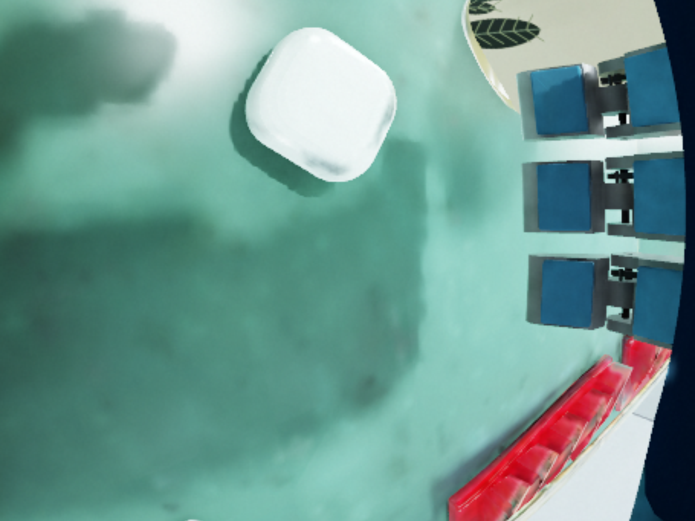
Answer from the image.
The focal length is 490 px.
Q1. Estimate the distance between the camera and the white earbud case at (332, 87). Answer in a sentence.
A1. The camera is 16.6 centimeters from the white earbud case at (332, 87).

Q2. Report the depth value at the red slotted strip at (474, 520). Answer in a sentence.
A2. The depth is 27.7 centimeters.

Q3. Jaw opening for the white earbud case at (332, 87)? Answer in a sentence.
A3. It measures about 5.1 centimeters.

